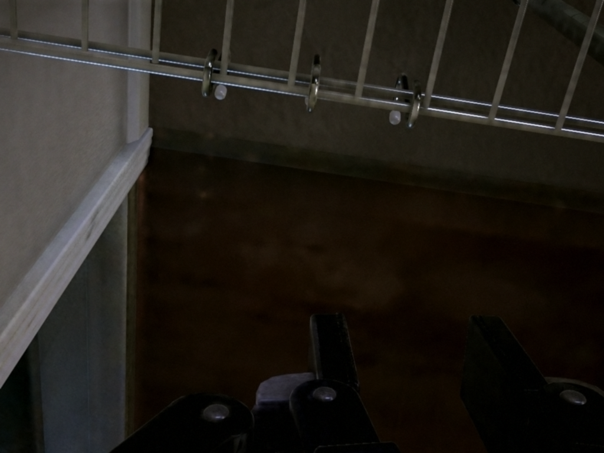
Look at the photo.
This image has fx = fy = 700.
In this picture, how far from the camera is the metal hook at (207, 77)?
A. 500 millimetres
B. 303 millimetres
B. 303 millimetres
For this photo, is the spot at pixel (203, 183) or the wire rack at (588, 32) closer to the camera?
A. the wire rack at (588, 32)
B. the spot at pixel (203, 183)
A. the wire rack at (588, 32)
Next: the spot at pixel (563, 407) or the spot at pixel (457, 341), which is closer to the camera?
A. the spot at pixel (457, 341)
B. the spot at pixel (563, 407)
B. the spot at pixel (563, 407)
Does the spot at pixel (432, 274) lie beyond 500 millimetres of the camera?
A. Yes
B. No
A. Yes
